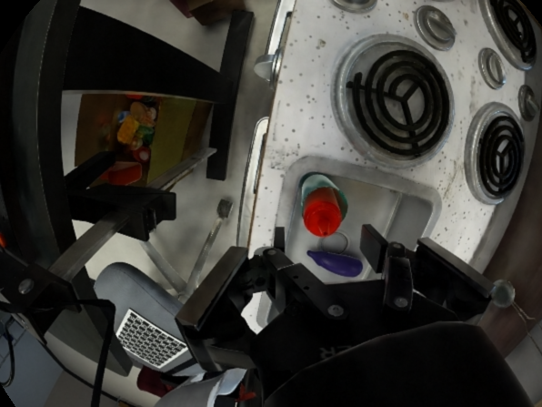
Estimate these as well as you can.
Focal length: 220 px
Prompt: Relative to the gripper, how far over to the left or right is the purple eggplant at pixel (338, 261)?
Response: 48 millimeters to the right

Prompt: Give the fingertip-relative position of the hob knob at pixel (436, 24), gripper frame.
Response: 118 millimeters to the right / 204 millimeters up / 26 millimeters forward

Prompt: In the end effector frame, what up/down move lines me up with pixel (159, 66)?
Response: 183 millimeters up

